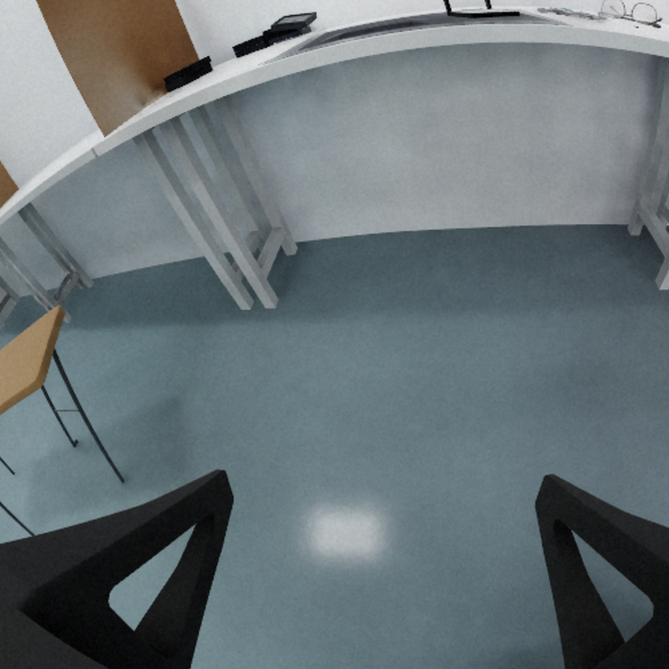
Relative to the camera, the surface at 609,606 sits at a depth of 16.5 inches.
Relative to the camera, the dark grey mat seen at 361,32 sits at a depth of 16.6 inches.
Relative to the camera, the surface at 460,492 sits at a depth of 27.2 inches.
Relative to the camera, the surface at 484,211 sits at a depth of 43.1 inches.
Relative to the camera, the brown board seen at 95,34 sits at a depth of 18.3 inches.
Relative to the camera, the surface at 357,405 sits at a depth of 35.4 inches.
